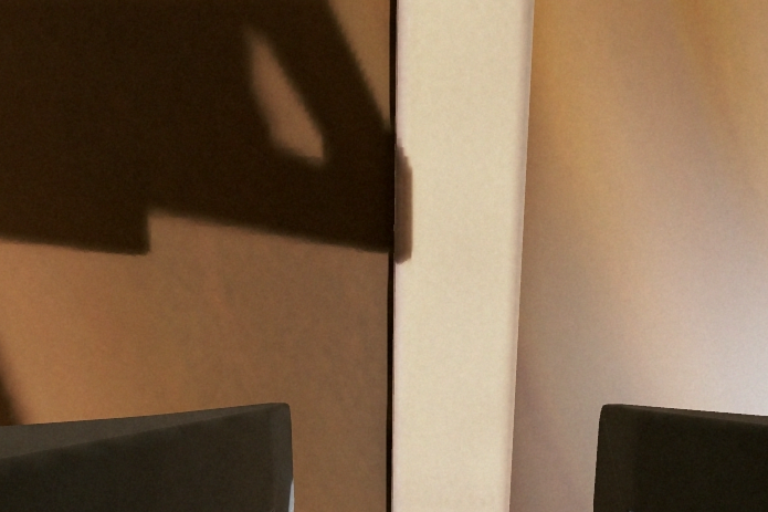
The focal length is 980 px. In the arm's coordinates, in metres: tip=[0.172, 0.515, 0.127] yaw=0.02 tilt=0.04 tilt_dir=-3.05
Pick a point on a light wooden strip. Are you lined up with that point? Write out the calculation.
Light wooden strip: at (443, 132)
Where the gripper would land: (442, 342)
Offset right in the image ≈ 0.000 m
Offset up in the image ≈ 0.031 m
Image right, in the arm's axes = (cos(yaw), sin(yaw)) = (cos(0.02), sin(0.02)) = (1.000, 0.020)
Image up, in the arm's axes = (-sin(yaw), cos(yaw)) = (-0.020, 1.000)
Move = offset right · image right + offset up · image up = 0.000 · (1.000, 0.020) + 0.031 · (-0.020, 1.000) = (-0.001, 0.031) m
Goal = tip + move = (0.172, 0.515) + (-0.001, 0.031) = (0.171, 0.546) m
Distance to move = √((-0.001)² + 0.031²) = 0.031 m
Lined up (within 0.02 m)? 0.031 ≥ 0.02, so no
